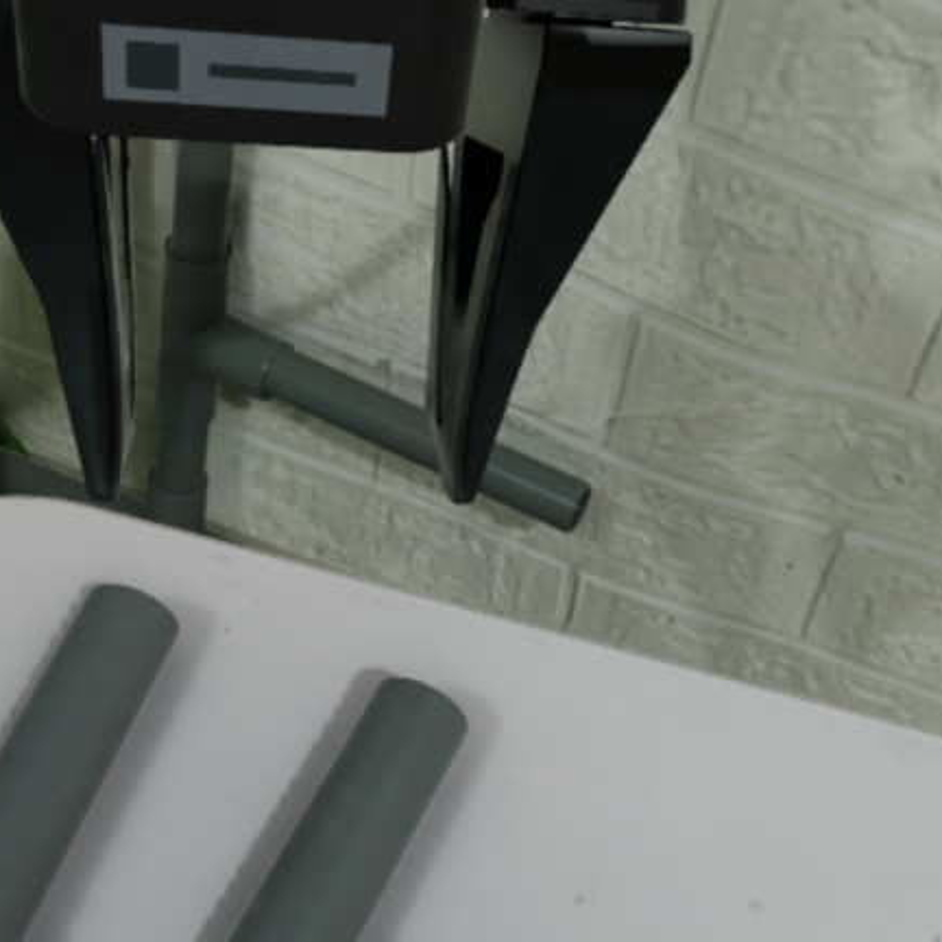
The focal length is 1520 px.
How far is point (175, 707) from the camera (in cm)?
40.4
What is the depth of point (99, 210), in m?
0.203
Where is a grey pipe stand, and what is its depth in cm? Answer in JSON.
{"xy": [201, 221], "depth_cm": 59.6}
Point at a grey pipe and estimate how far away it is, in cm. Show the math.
Position in the image: (339, 831)
Edge pixels: (309, 801), (403, 856)
Size in the image = sqrt((403 - 309)^2 + (856 - 801)^2) = 109 px
Physical size: about 2.6 cm
Distance = focal length * physical size / size in the image = 1520 * 2.6 / 109 = 36.3 cm
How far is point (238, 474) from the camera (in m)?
0.724
